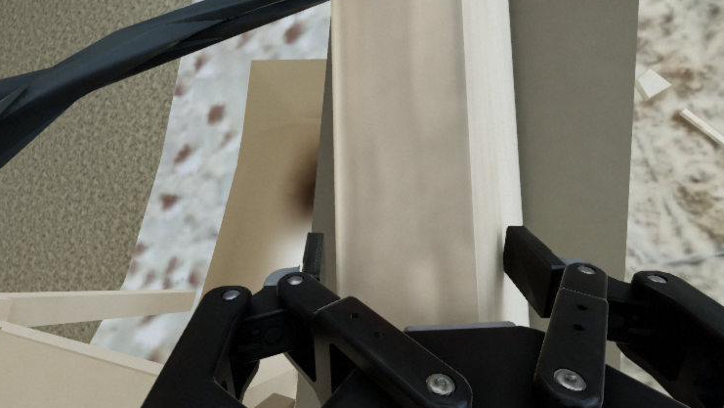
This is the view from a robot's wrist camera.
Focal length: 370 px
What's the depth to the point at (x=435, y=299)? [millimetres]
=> about 122 millimetres
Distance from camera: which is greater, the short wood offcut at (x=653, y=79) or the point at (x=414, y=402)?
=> the short wood offcut at (x=653, y=79)
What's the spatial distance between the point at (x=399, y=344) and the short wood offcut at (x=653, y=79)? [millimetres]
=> about 1061 millimetres
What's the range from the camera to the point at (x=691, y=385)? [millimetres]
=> about 98 millimetres
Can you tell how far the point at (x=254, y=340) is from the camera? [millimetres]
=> about 108 millimetres
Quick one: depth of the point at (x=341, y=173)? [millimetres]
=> about 143 millimetres
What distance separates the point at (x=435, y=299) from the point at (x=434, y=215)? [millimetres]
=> about 28 millimetres
